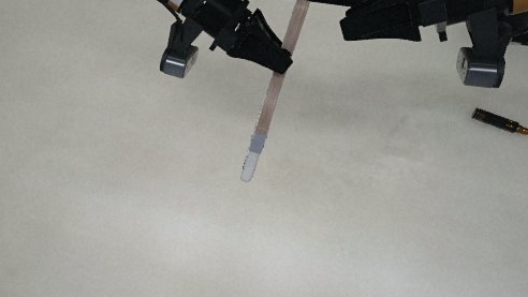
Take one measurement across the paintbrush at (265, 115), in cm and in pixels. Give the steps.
True span ≈ 14.3 cm
Endpoints: (244, 182), (279, 74)
Span in the image = √((279 − 244)² + (182 − 74)²) = 114 px
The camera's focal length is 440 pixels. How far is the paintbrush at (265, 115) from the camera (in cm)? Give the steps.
Depth = focal length × true span / span in the image = 440 × 14.3 / 114 = 55.2 cm
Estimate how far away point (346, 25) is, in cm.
43.4
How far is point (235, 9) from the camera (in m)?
0.51
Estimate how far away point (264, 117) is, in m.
0.55
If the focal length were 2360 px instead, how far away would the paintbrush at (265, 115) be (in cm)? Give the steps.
Depth = focal length × true span / span in the image = 2360 × 14.3 / 114 = 296.0 cm
